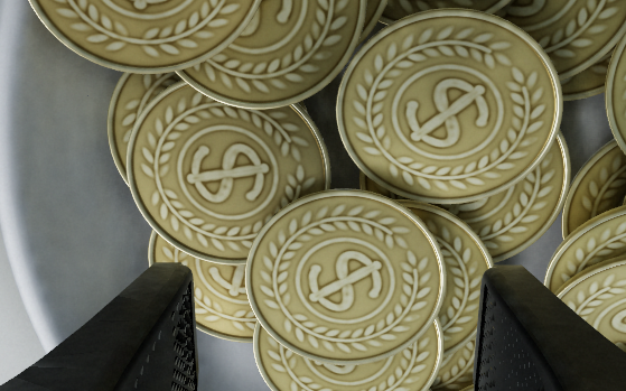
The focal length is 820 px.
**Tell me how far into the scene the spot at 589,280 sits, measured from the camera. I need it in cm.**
13.5 centimetres

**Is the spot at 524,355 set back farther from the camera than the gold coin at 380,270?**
no

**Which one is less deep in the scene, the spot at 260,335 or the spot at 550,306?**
the spot at 550,306

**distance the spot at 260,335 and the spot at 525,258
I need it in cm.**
4.9 centimetres

